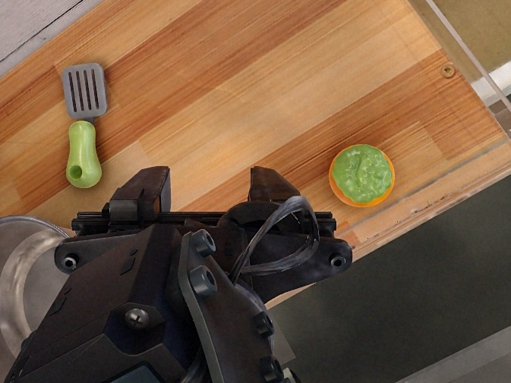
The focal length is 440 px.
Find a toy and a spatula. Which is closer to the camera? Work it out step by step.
Toy: pixel (366, 180), depth ≈ 23.2 cm
Spatula: pixel (84, 149), depth ≈ 30.7 cm
Comparison: 23.2 < 30.7
Closer to the camera: toy
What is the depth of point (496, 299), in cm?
70.6
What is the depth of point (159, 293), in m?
0.073
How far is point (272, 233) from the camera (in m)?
0.147
